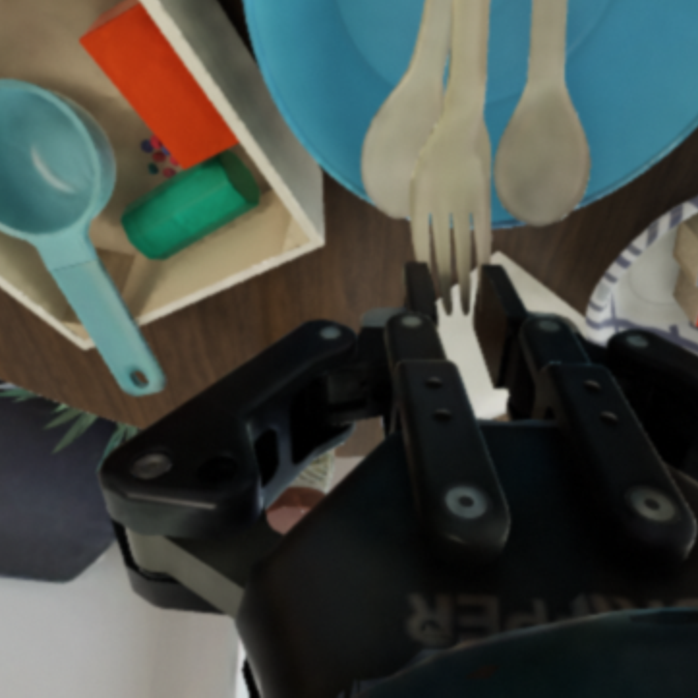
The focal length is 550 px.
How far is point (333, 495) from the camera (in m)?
0.083
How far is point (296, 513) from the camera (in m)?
0.308
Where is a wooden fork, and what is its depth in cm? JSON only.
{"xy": [461, 126], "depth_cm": 15.3}
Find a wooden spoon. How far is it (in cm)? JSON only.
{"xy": [555, 140], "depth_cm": 22.5}
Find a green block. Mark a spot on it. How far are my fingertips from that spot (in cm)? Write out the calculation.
Where the fingertips would meet: at (450, 289), depth ≈ 17.1 cm
Green block: at (223, 173), depth ≈ 24.5 cm
Ahead = object depth - fingertip depth = 24.5 - 17.1 = 7.4 cm
Right of the fingertips ≈ -9.1 cm
Down from the fingertips ≈ -5.4 cm
Straight-line distance = sqrt(ahead^2 + right^2 + down^2) = sqrt(7.4^2 + (-9.1)^2 + (-5.4)^2) = 12.9 cm
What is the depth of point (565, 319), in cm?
14.1
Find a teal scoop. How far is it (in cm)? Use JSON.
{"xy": [64, 161], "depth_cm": 25.0}
